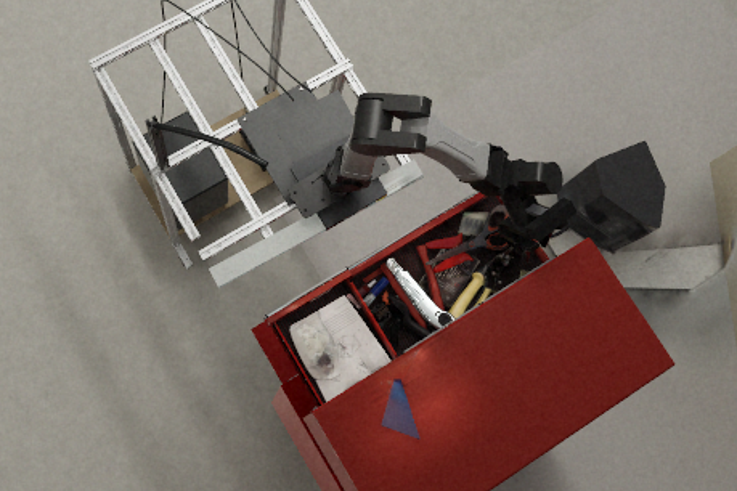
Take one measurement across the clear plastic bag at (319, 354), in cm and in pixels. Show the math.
Actual span: about 11.8 cm
Opposite edges: (302, 319), (331, 378)
Span in the image = sqrt((331 - 302)^2 + (378 - 319)^2) = 66 px
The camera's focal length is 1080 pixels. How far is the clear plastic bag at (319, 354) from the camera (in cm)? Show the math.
Distance = focal length * actual span / span in the image = 1080 * 11.8 / 66 = 193.1 cm
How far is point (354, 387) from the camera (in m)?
1.850
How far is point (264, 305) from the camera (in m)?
2.924
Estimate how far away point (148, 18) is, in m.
3.162
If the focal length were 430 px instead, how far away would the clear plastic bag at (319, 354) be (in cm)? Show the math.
Distance = focal length * actual span / span in the image = 430 * 11.8 / 66 = 76.9 cm
